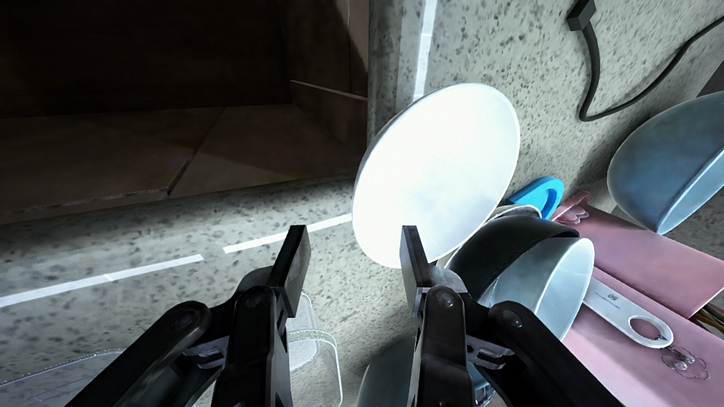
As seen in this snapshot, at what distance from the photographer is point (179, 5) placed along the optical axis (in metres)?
0.651

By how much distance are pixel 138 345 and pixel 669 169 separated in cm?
50.2

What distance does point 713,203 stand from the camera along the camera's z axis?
1.244ft

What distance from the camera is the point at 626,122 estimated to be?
0.319 m

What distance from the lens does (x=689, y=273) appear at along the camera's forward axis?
27.0cm

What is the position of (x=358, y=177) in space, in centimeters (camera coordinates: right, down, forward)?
(-0.2, -1.3, 11.1)

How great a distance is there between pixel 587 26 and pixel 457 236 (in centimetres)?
21.5

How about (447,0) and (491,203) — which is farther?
(491,203)

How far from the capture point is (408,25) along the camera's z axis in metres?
0.139

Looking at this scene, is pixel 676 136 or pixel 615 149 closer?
pixel 676 136

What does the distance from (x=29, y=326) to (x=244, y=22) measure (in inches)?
36.11

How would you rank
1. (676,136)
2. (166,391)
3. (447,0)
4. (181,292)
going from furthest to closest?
(676,136) > (181,292) > (447,0) > (166,391)

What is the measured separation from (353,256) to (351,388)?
0.332 meters

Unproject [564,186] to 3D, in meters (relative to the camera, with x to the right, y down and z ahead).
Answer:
(0.317, -0.027, 0.340)

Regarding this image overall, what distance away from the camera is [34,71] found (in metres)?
0.606

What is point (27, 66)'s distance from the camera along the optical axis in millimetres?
598

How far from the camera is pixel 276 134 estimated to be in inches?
16.54
